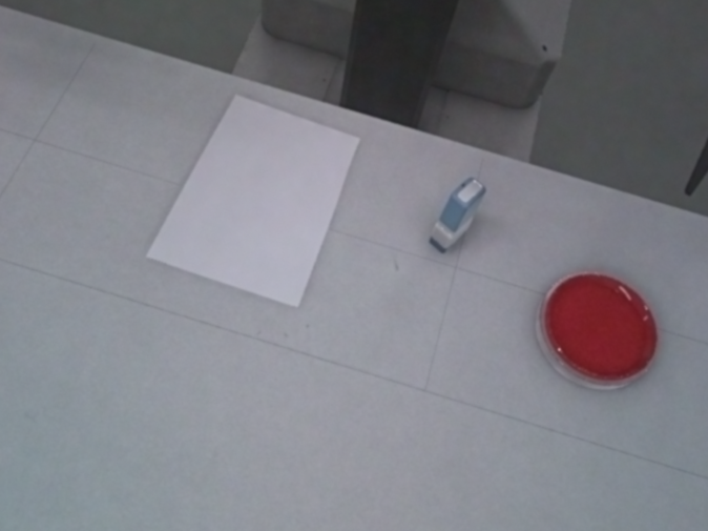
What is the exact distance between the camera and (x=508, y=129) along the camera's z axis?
1.16 meters

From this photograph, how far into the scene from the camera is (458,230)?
18.37 inches

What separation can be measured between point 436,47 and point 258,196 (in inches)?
20.28

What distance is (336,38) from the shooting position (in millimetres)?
1149

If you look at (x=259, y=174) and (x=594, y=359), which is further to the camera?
(x=259, y=174)

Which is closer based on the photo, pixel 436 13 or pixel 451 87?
pixel 436 13

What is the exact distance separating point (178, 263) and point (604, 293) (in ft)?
0.93

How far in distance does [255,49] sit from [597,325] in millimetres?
870

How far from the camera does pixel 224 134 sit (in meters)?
0.51

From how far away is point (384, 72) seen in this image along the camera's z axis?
97.4 centimetres

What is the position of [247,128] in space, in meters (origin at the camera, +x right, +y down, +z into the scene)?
(-0.077, -0.099, 0.512)

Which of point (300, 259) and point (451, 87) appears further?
point (451, 87)

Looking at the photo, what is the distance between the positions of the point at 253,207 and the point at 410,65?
540 millimetres

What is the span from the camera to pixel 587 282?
1.564 ft

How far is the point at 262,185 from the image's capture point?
1.615 feet

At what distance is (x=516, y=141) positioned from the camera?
3.775 ft

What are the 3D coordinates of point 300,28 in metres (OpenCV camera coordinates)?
(-0.086, -0.382, 1.152)
